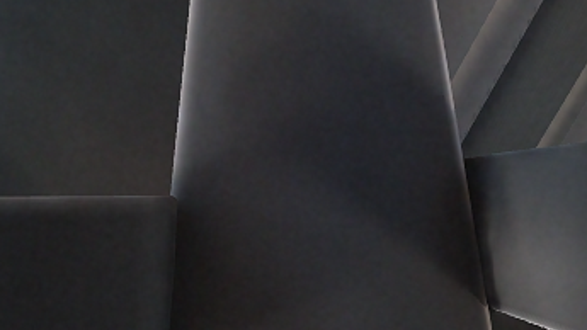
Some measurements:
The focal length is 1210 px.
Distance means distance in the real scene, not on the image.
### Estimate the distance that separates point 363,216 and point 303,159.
approx. 6 millimetres

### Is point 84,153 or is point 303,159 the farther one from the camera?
point 84,153

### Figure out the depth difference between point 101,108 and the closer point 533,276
approx. 196 millimetres

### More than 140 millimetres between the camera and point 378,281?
no

